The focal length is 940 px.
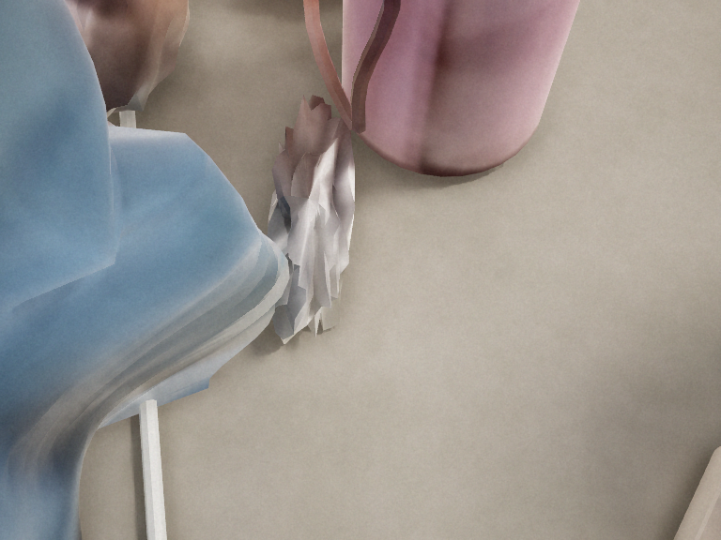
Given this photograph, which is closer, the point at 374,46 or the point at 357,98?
the point at 374,46

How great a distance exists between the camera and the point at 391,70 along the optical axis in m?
0.31

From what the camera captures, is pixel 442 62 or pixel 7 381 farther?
pixel 442 62

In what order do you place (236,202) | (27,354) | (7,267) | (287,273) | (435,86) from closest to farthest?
(7,267) < (27,354) < (236,202) < (287,273) < (435,86)

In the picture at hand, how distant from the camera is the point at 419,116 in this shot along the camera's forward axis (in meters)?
0.32

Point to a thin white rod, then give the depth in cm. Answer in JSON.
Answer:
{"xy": [150, 431], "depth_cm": 30.6}

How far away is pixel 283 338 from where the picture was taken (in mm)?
316

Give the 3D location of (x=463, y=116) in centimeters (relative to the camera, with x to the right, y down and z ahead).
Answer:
(3.5, -5.2, 31.9)

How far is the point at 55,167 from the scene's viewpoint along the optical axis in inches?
6.21

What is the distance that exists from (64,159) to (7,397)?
0.215ft

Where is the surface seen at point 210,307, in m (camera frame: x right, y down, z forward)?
(-0.041, 0.010, 0.255)

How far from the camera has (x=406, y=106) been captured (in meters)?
0.32

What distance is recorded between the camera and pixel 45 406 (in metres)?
0.22

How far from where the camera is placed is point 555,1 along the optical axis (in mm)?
279

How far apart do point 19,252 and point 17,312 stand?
2.2 cm

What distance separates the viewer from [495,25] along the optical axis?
0.28m

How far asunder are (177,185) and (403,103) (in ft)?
0.45

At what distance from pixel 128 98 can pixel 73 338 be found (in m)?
0.16
